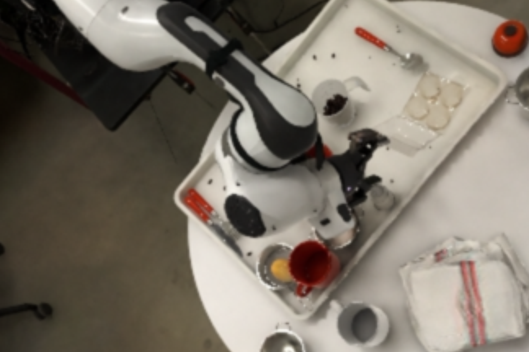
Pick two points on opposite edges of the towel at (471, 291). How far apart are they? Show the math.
Physical size ≈ 16.4 cm
Endpoints: (463, 252), (483, 343)
Size in the image = √((483 - 463)² + (343 - 252)²) = 93 px
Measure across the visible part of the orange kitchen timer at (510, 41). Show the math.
Physical size ≈ 6.9 cm
Endpoints: (510, 21), (510, 58)
Size in the image = 58 - 21 = 37 px
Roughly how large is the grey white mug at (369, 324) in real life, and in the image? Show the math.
Physical size ≈ 10.0 cm
Endpoints: (336, 322), (388, 326)
Size in the image = √((388 - 336)² + (326 - 322)²) = 52 px
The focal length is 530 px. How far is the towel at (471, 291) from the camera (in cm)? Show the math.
Depth = focal length × physical size / size in the image = 530 × 16.4 / 93 = 93.5 cm
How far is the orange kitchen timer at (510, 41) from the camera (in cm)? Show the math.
Depth = focal length × physical size / size in the image = 530 × 6.9 / 37 = 98.8 cm
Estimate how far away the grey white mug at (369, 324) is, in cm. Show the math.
Depth = focal length × physical size / size in the image = 530 × 10.0 / 52 = 101.9 cm
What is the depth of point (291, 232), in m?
1.161
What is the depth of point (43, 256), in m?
2.309
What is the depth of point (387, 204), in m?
1.077
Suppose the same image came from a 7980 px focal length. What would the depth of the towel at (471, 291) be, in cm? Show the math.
Depth = focal length × physical size / size in the image = 7980 × 16.4 / 93 = 1407.2 cm
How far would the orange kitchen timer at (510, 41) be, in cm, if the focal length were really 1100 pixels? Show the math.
Depth = focal length × physical size / size in the image = 1100 × 6.9 / 37 = 205.1 cm
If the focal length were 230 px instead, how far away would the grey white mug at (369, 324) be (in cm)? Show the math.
Depth = focal length × physical size / size in the image = 230 × 10.0 / 52 = 44.2 cm
